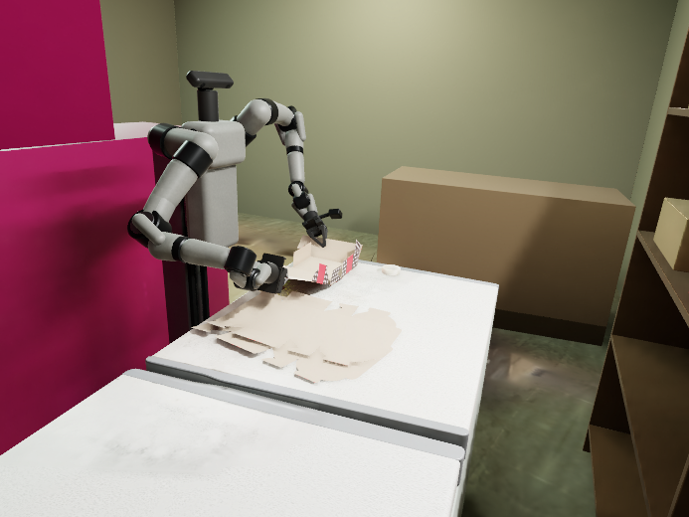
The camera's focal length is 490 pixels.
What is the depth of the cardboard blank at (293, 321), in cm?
131.7
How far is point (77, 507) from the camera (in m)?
0.699
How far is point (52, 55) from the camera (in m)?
1.620
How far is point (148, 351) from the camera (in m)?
2.267
